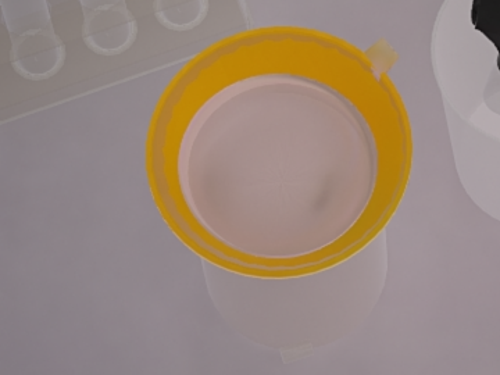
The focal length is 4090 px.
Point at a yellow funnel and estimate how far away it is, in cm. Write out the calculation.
Location: (292, 164)
Edge pixels: (147, 176), (397, 209)
Size in the image = √((397 - 147)² + (209 - 176)²) = 252 px
Actual size ≈ 10.7 cm
Depth = focal length × actual size / size in the image = 4090 × 10.7 / 252 = 173.7 cm
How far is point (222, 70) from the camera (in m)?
1.76
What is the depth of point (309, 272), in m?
1.72
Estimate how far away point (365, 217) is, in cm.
173.9
